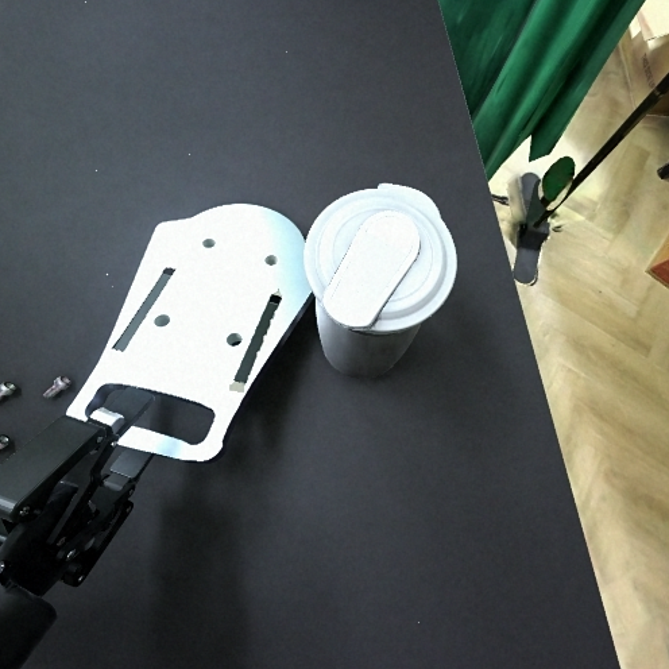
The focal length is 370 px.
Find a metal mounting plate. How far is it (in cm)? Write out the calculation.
Pixel: (215, 297)
Endpoints: (143, 451), (262, 206)
Apparent size = √((262 - 143)² + (451 - 206)²) = 272 px
Physical size ≈ 27.8 cm
Depth = focal length · physical size / apparent size = 370 · 27.8 / 272 = 37.8 cm
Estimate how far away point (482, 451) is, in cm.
40.6
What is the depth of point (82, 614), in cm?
33.4
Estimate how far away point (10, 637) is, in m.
0.189
